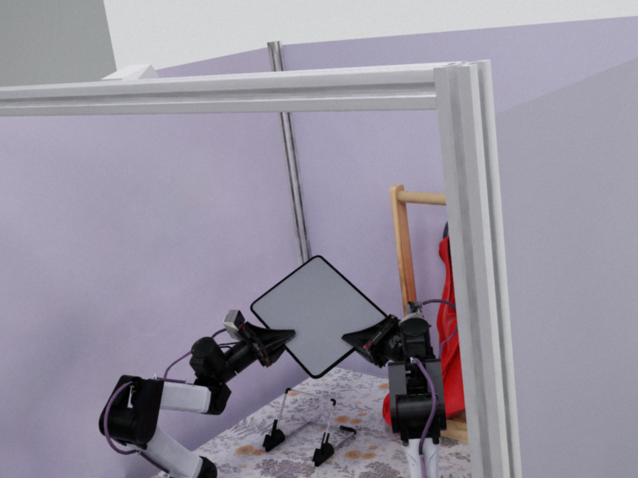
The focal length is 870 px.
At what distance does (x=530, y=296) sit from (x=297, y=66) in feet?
5.063

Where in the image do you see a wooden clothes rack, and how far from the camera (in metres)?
(404, 261), 2.145 metres

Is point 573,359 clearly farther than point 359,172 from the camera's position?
No

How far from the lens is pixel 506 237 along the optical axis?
0.884 metres

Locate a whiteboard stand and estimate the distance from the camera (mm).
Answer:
(271, 444), 2140 mm

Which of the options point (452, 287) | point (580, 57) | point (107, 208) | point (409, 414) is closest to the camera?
point (409, 414)

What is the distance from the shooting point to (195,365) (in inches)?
72.85

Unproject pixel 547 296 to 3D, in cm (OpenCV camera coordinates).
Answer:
(25.5, 6.4, 96.8)

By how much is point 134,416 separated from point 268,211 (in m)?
0.910

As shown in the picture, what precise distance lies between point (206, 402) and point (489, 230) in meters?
1.133

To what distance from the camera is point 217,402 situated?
1.859 meters

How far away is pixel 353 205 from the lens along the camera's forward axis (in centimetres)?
237.6

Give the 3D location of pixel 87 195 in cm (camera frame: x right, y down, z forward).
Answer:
(-52.3, -9.9, 196.0)

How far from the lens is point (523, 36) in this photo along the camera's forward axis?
1914 mm

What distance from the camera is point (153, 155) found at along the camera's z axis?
2092mm

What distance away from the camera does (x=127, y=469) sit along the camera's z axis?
6.930 ft

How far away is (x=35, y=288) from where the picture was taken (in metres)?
1.877

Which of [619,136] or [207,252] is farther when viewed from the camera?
[207,252]

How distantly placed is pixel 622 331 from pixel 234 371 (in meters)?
0.976
